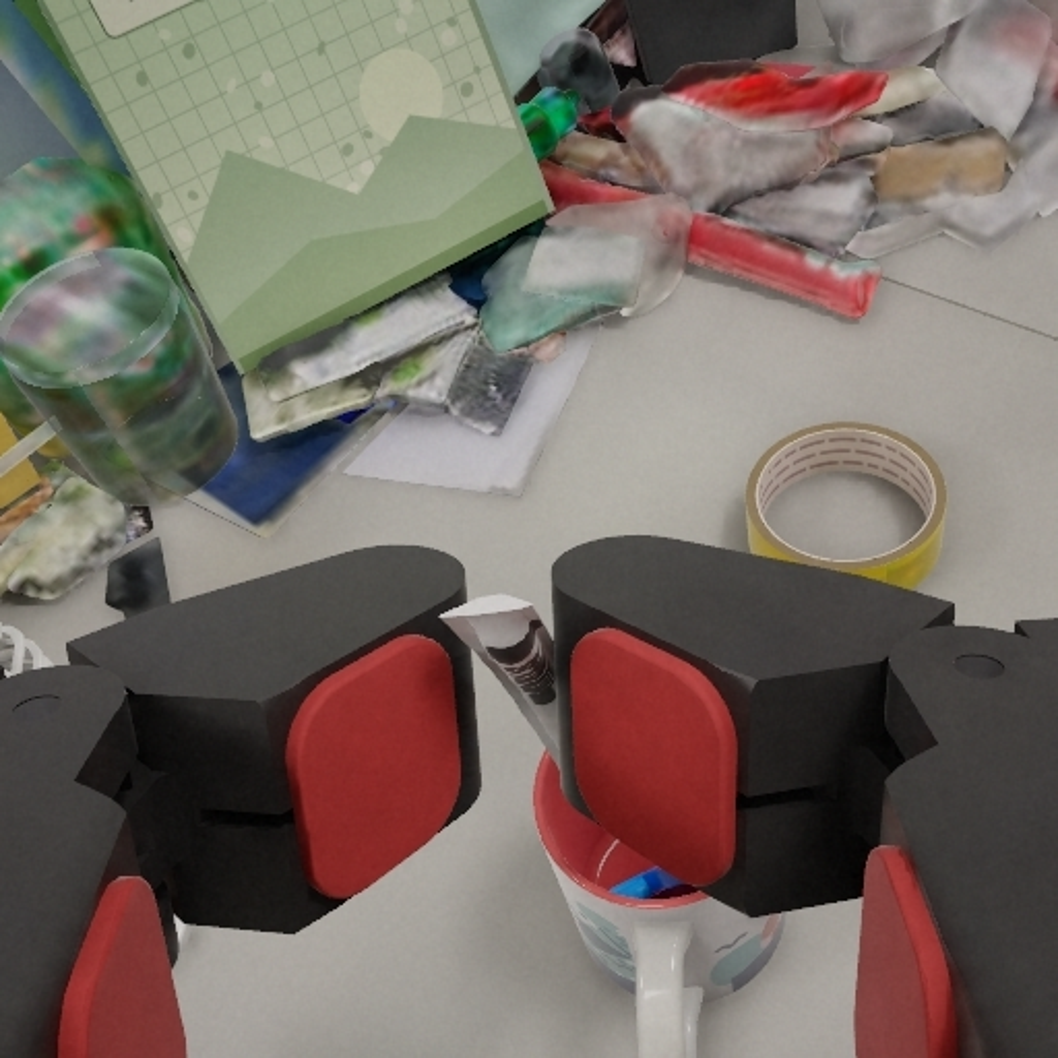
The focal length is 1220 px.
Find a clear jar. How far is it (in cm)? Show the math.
Location: (98, 370)
Edge pixels: (60, 261), (179, 499)
Span in pixels = sqrt((179 - 60)**2 + (499 - 261)**2) = 266 px
Actual span ~ 13.4 cm
Depth = focal length * actual span / span in pixels = 1220 * 13.4 / 266 = 61.5 cm
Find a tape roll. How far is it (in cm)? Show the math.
Location: (771, 468)
Edge pixels: (750, 475), (944, 519)
Span in pixels = sqrt((944 - 750)**2 + (519 - 475)**2) = 199 px
Actual span ~ 8.6 cm
Depth = focal length * actual span / span in pixels = 1220 * 8.6 / 199 = 52.7 cm
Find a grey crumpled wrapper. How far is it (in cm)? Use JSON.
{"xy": [846, 201], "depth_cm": 67.1}
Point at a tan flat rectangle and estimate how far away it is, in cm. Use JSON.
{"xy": [908, 174], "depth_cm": 69.1}
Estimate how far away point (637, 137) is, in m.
0.71
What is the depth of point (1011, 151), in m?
0.70
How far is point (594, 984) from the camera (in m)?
0.45
